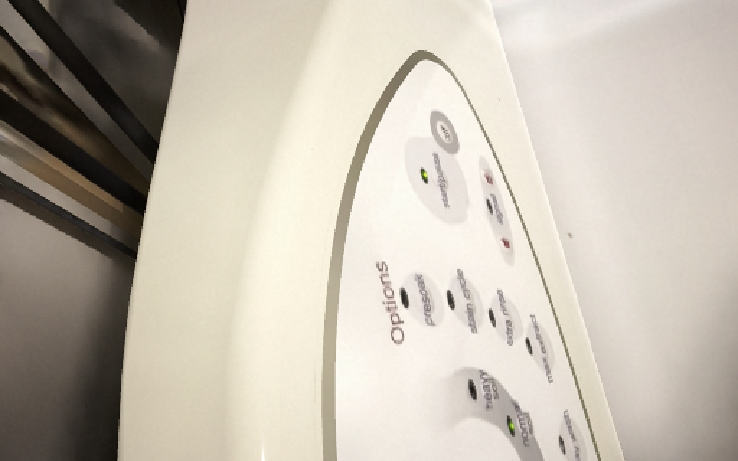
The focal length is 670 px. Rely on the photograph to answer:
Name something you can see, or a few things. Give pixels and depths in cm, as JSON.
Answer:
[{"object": "heavy soil button", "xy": [489, 386], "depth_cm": 21.7}, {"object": "control panel", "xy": [522, 421], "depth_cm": 22.3}, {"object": "stain cycle button", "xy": [470, 301], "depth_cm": 22.9}, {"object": "presoak button", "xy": [425, 301], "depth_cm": 21.2}]

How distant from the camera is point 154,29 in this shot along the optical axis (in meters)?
0.955

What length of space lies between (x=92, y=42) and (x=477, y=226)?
67.6 centimetres

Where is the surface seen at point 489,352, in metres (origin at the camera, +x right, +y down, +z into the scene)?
(0.041, 0.041, 0.226)

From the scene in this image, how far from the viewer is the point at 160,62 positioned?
36.84 inches

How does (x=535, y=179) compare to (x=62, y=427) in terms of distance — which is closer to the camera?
(x=535, y=179)

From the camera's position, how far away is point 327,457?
16.6 cm

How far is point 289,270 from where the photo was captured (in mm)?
182

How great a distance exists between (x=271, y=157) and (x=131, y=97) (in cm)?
68.8

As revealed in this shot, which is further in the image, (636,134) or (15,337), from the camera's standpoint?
(15,337)

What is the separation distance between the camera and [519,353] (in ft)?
0.784

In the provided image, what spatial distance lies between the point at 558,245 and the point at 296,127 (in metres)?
0.144

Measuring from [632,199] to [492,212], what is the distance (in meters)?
0.080

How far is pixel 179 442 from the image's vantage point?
0.166 m

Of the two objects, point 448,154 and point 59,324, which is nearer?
point 448,154

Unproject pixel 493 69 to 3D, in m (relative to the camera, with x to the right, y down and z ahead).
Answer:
(0.060, -0.077, 0.319)

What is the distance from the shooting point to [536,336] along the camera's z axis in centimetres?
25.3

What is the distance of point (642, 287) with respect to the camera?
290 mm
